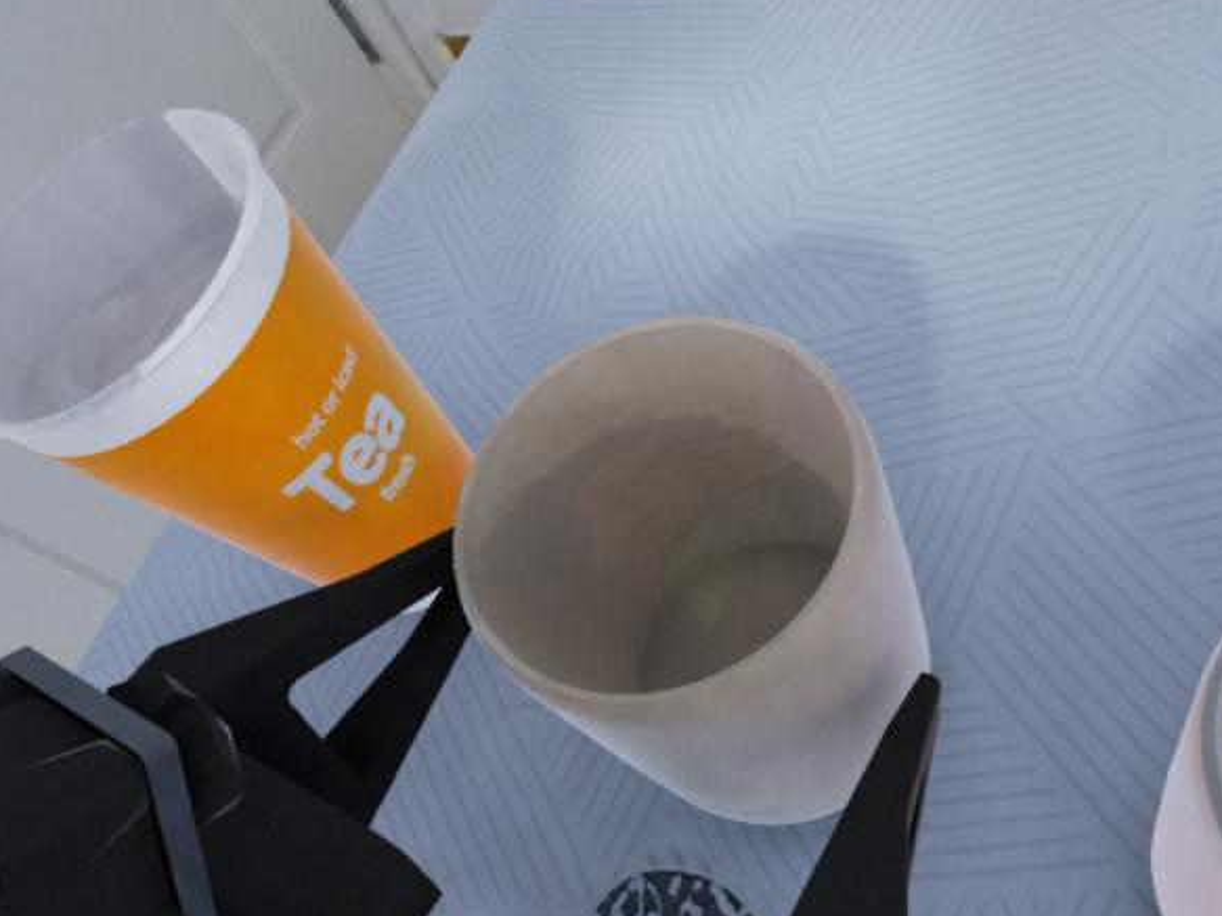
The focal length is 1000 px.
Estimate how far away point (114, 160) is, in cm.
24.0
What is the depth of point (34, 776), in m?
0.084
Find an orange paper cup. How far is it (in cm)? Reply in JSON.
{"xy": [216, 302], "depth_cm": 19.4}
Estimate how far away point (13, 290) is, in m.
0.241
